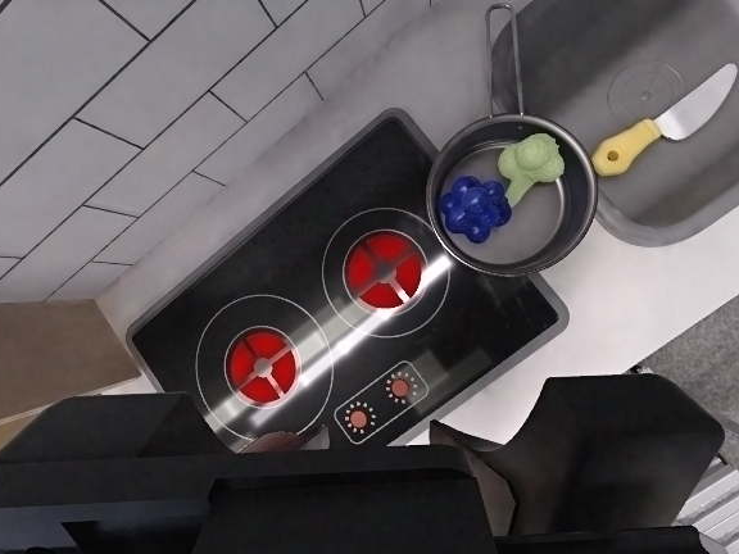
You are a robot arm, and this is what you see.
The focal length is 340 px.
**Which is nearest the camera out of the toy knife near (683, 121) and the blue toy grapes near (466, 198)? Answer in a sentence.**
Of the toy knife near (683, 121) and the blue toy grapes near (466, 198), the camera is closer to the blue toy grapes.

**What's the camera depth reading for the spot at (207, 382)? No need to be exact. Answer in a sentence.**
The photo places the spot at (207, 382) at a depth of 0.26 m.

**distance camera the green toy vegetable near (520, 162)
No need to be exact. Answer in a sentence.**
The distance between the lens and the green toy vegetable near (520, 162) is 0.19 m.

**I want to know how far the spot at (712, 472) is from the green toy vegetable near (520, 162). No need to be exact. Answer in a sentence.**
As the crow flies, the spot at (712, 472) to the green toy vegetable near (520, 162) is 0.23 m.

